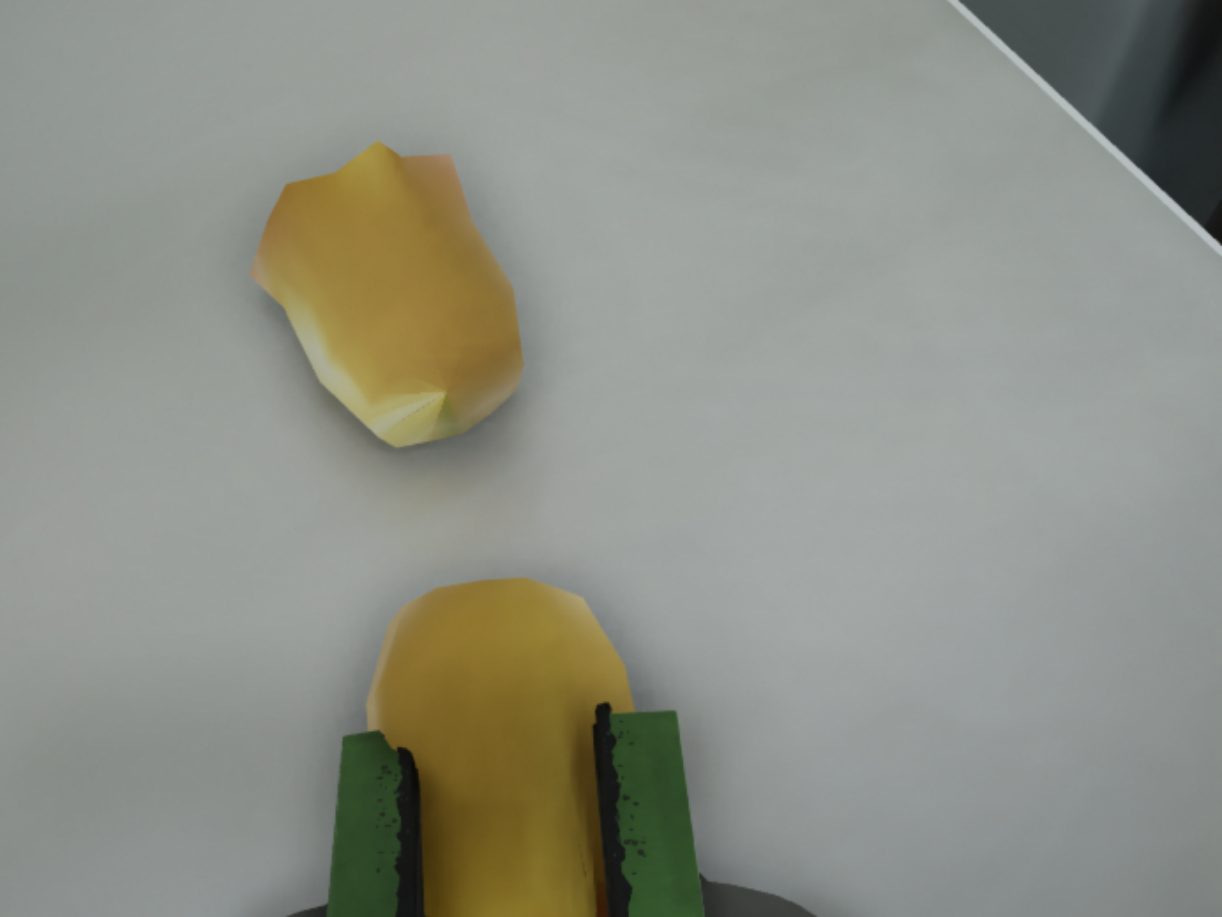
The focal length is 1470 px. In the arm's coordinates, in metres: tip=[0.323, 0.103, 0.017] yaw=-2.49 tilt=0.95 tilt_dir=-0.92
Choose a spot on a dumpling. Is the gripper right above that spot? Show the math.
Dumpling: pixel (392, 246)
Going straight down, the gripper lands at: (520, 830)
Offset right in the image ≈ -0.012 m
Offset up in the image ≈ 0.068 m
Image right, in the arm's axes = (cos(yaw), sin(yaw)) = (cos(-2.49), sin(-2.49)) = (-0.795, -0.606)
Image up, in the arm's axes = (-sin(yaw), cos(yaw)) = (0.606, -0.795)
Move = offset right * image right + offset up * image up = -0.012 * (-0.795, -0.606) + 0.068 * (0.606, -0.795) = (0.051, -0.047) m
Goal = tip + move = (0.323, 0.103) + (0.051, -0.047) = (0.374, 0.056) m
Length of the move = sqrt(0.051^2 + (-0.047)^2) = 0.069 m
Lined up (within 0.02 m)? 0.069 >= 0.02, so no
